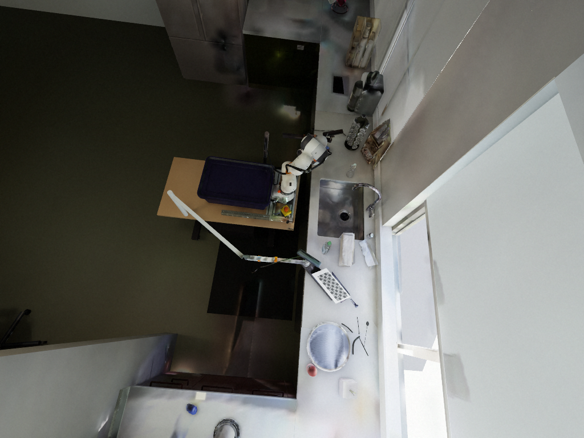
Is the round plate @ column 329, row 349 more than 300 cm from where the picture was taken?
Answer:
No.
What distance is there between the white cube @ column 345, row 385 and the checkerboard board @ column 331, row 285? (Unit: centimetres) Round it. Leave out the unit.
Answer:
68
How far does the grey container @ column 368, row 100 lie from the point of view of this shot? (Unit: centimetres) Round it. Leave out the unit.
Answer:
266
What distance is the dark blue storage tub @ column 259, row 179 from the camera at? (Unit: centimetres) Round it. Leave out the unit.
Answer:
235
